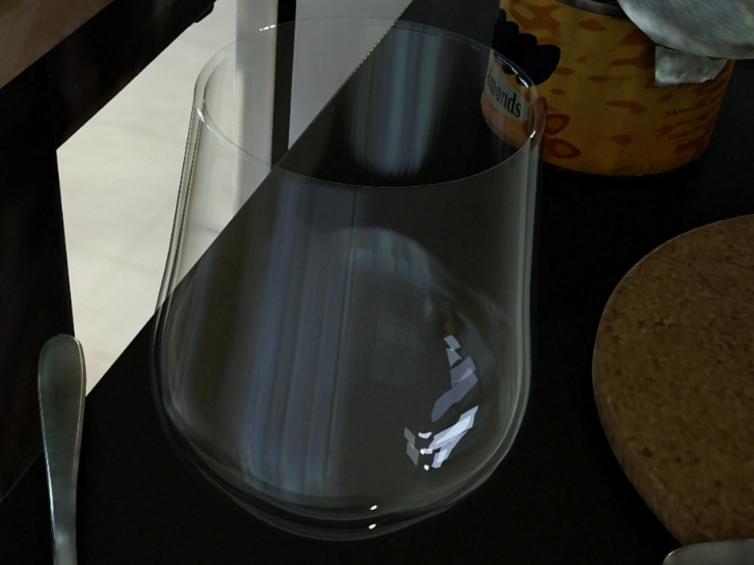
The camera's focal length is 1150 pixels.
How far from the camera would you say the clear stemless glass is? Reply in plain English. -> Seen from the camera, the clear stemless glass lies at a depth of 22.1 cm.
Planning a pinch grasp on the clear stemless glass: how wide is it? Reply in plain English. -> To fit around the clear stemless glass, the fingers should spread 7.7 cm.
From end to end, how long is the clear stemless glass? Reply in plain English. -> The actual length of the clear stemless glass is close to 11.6 cm.
